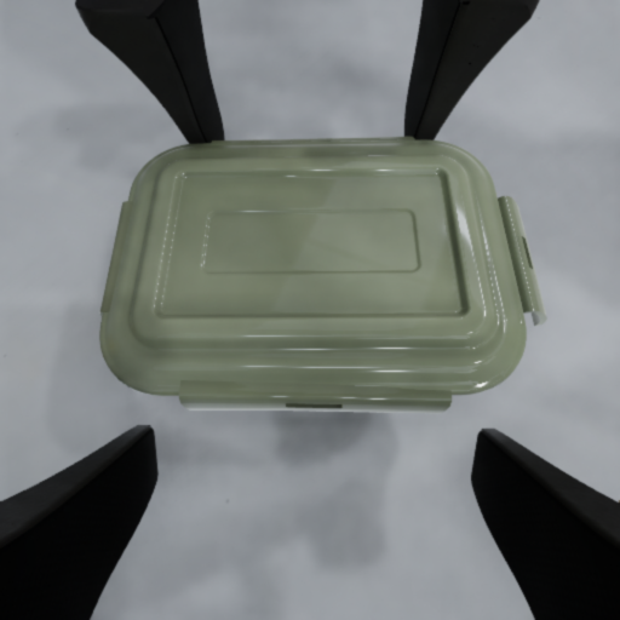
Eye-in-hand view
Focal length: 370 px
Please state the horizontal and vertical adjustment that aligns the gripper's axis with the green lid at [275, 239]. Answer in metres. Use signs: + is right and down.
(-0.015, -0.067)
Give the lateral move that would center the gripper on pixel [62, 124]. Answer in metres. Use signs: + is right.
-0.161
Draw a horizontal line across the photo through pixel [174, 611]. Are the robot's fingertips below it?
no
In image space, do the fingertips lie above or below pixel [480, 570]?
above
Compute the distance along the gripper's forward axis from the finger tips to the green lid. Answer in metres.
0.024
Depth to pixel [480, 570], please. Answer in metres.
0.139
